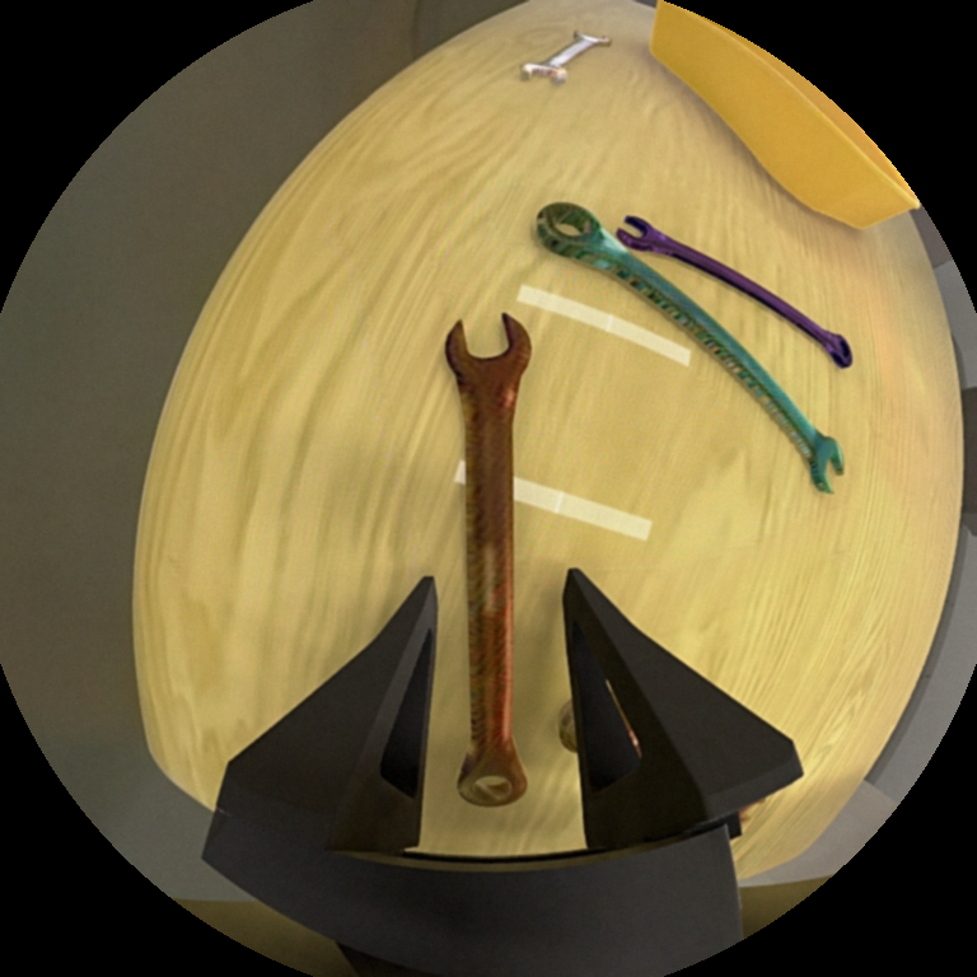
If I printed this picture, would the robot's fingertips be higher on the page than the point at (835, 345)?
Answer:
No
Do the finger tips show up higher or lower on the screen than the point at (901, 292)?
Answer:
Lower
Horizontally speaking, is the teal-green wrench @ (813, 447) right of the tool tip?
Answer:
Yes
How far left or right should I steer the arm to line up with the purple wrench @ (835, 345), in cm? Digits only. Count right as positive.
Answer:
17.0
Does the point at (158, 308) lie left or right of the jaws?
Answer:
left
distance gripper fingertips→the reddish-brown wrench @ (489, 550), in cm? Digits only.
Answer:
1.1
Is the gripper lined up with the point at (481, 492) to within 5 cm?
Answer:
Yes
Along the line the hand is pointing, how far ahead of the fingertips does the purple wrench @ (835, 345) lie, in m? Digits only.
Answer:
0.059
